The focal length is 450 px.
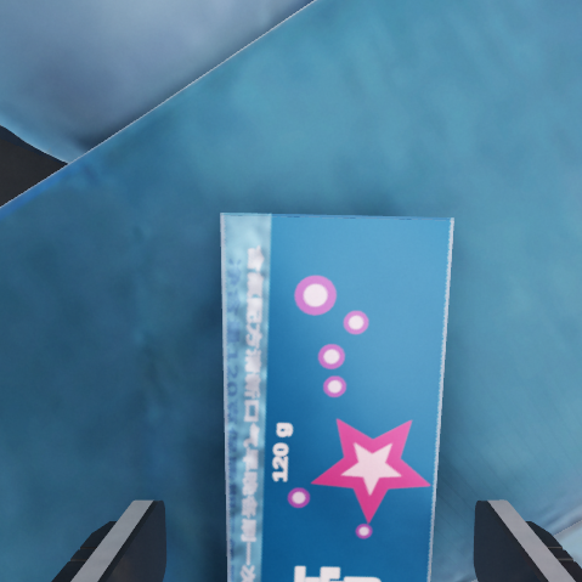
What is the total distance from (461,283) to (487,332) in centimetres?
1.7

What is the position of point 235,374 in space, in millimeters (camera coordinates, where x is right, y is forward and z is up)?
(-12, 102, -19)

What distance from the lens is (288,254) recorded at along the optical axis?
100mm

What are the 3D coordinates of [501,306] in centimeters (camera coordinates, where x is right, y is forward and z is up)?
(6.4, 13.4, -0.5)

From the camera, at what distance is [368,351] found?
0.101m

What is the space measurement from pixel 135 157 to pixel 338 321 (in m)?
0.081

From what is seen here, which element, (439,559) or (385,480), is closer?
(385,480)

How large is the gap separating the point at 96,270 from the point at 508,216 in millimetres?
124

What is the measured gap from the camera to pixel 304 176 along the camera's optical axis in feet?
0.444

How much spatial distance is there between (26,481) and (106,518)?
0.028 meters

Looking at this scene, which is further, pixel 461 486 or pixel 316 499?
pixel 461 486

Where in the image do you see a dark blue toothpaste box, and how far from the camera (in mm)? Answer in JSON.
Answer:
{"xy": [363, 546], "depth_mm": 103}

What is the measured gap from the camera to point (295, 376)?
0.333 ft

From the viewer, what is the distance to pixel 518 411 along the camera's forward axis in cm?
13.5

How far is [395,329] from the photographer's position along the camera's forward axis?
10.0cm

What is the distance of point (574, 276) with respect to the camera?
0.133 metres

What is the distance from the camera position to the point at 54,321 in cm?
14.1
